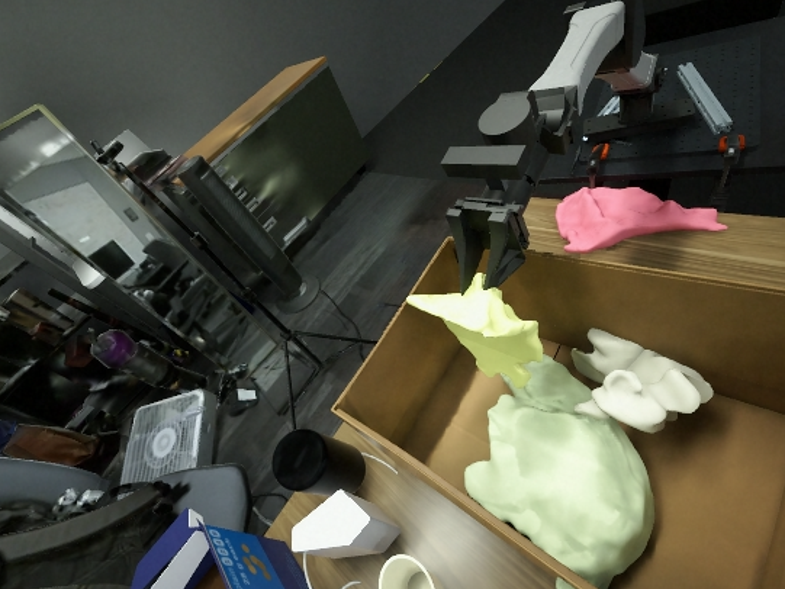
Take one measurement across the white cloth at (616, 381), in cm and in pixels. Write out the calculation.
Physical size ≈ 19.0 cm
Edges: (574, 365), (693, 411)
Size in pixels = √((693 - 574)² + (411 - 365)²) = 128 px
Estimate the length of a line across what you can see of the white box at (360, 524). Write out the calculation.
Physical size ≈ 16.4 cm
Edges: (297, 524), (396, 524)
Size in pixels = 396 - 297 = 99 px
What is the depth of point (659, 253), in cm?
70.1
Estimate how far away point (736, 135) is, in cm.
70.1
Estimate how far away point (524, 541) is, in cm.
32.2
